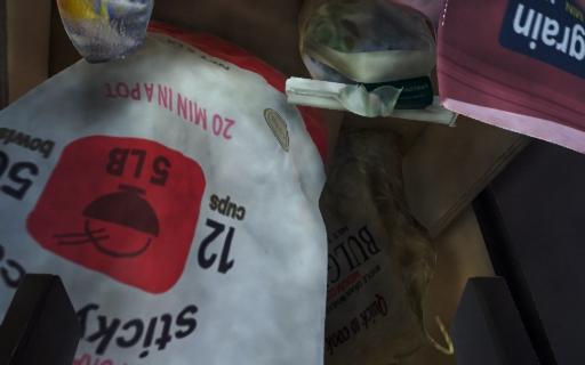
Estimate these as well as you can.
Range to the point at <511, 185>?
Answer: About 0.375 metres.
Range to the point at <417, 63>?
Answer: About 0.289 metres.
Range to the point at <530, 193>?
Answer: About 0.356 metres.
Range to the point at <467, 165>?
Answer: About 0.387 metres.
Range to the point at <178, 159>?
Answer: About 0.256 metres.
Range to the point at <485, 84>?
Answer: About 0.182 metres.
